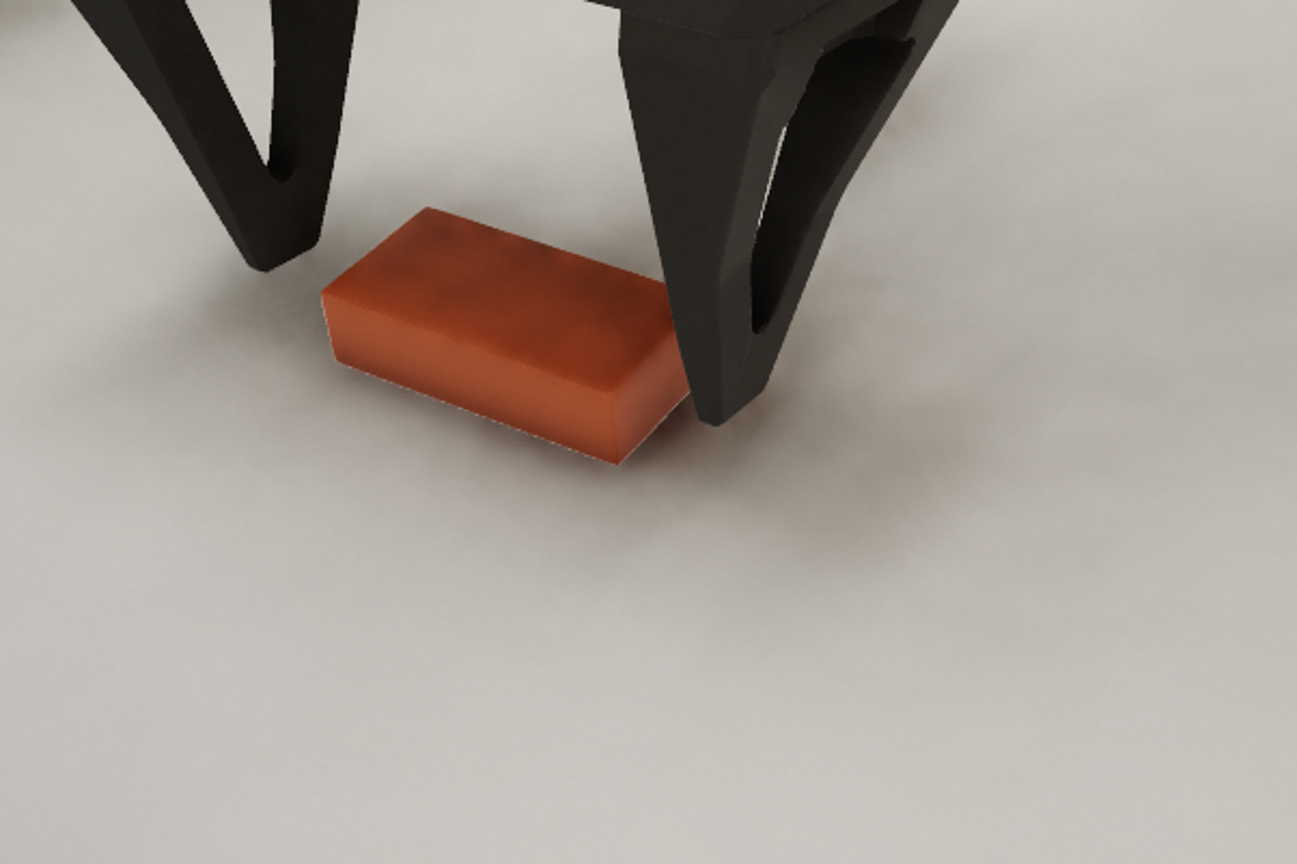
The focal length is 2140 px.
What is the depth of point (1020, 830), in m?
0.28
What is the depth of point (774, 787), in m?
0.28
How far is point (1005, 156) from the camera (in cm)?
40.4
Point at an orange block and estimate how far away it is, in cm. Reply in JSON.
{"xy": [401, 304], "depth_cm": 34.7}
